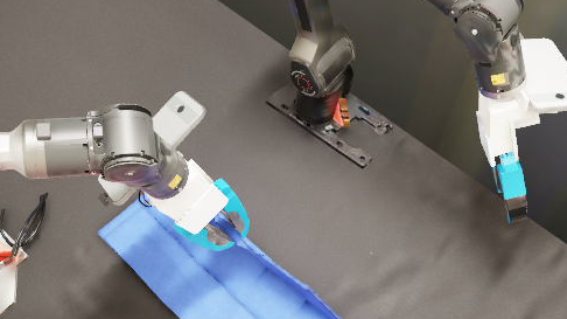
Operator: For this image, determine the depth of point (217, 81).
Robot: 1.25 metres.
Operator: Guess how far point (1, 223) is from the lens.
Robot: 1.09 metres or so.
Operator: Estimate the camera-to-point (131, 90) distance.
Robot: 1.23 metres.
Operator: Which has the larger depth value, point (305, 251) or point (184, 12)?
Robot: Point (184, 12) lies farther out.
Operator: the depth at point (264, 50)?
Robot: I'd say 1.29 metres.
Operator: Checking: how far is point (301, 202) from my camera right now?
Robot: Roughly 1.14 metres from the viewpoint.
